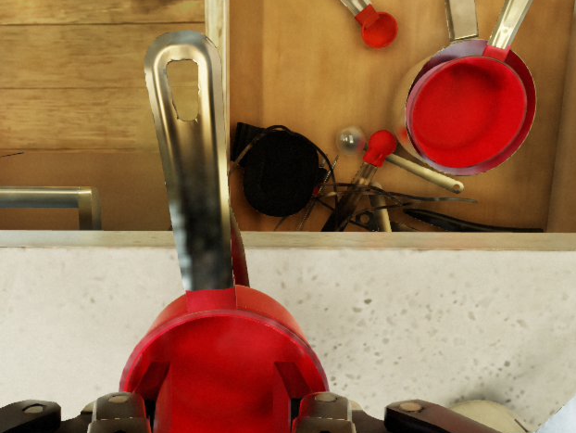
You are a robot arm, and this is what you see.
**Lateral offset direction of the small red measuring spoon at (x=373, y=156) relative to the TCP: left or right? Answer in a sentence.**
For alignment with the small red measuring spoon at (x=373, y=156), the direction of travel is right.

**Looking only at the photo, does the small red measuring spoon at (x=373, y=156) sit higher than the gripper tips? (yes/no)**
Yes.

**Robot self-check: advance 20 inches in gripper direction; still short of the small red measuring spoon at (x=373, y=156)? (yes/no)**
No.

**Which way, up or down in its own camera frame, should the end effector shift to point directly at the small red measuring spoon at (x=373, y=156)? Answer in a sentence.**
Aiming the end effector at the small red measuring spoon at (x=373, y=156) requires, in the camera image, a move up.

